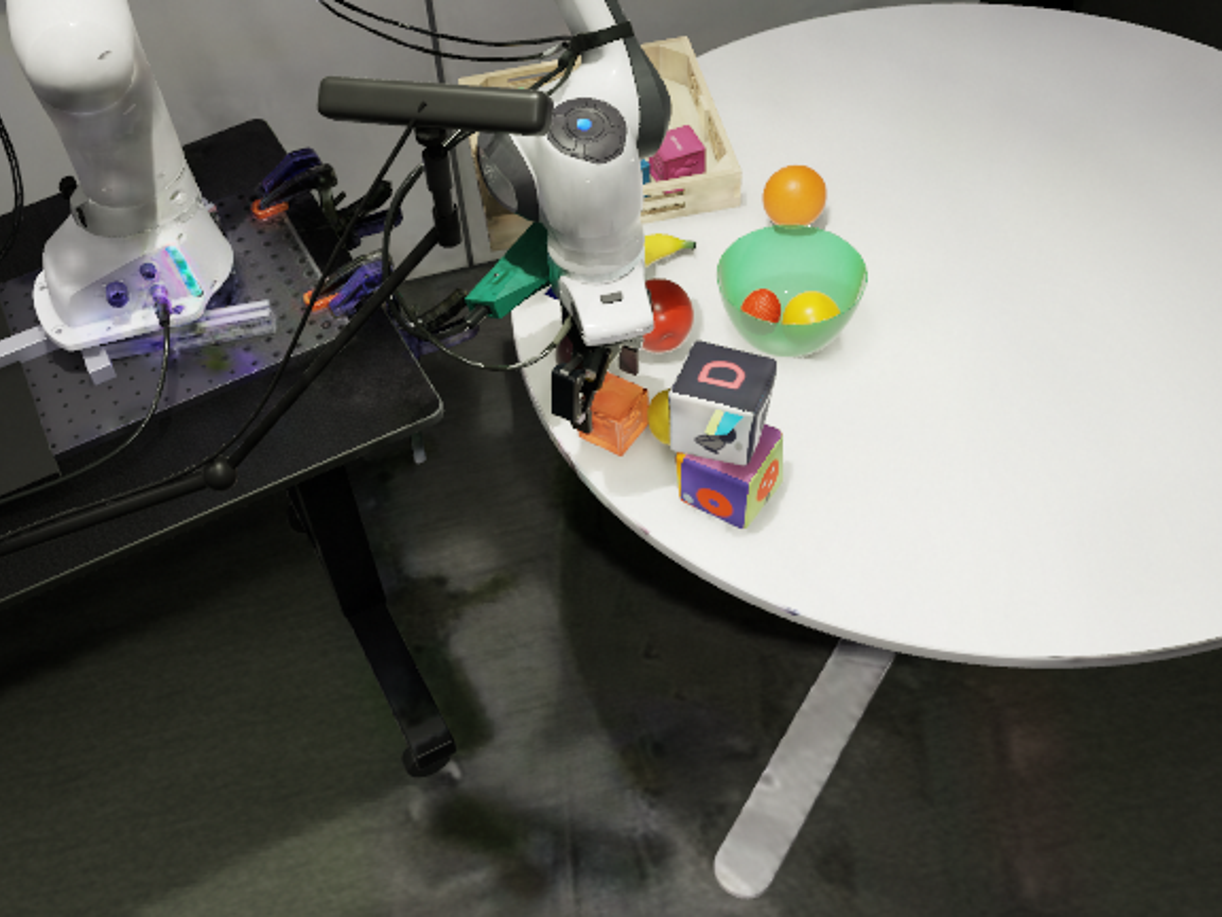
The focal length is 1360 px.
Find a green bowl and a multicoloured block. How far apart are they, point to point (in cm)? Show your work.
Green bowl: at (839, 279), depth ≈ 145.1 cm
Multicoloured block: at (745, 491), depth ≈ 126.3 cm
Gap in the image plane ≈ 26.5 cm
Depth gap = 145.1 − 126.3 = 18.8 cm
Total distance = √(gap in the image plane² + depth gap²) = √(26.5² + 18.8²) = 32.5 cm
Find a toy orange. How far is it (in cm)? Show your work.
Pixel: (783, 189)
Edges: (762, 195), (826, 195)
Span in pixels = 826 − 762 = 64 px
True span ≈ 7.1 cm
Distance from the camera = focal length × true span ÷ span in pixels = 1360 × 7.1 ÷ 64 = 150.9 cm
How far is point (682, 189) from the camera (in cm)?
162.7
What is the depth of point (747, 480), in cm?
125.6
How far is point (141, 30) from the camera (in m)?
2.181
